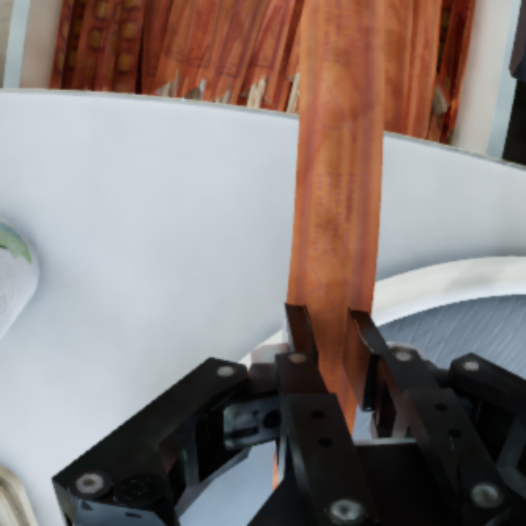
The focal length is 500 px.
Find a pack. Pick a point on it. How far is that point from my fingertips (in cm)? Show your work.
Where the fingertips would meet: at (320, 328), depth ≈ 17.5 cm
Pack: at (328, 96), depth ≈ 14.1 cm
Forward = object depth - fingertip depth = 14.1 - 17.5 = -3.4 cm
Right of the fingertips ≈ 0.0 cm
Down from the fingertips ≈ -7.1 cm
Straight-line distance = √(forward² + right² + down²) = √((-3.4)² + 0.0² + (-7.1)²) = 7.9 cm
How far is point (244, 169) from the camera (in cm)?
24.8
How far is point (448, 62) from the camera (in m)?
0.34
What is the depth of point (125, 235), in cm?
26.1
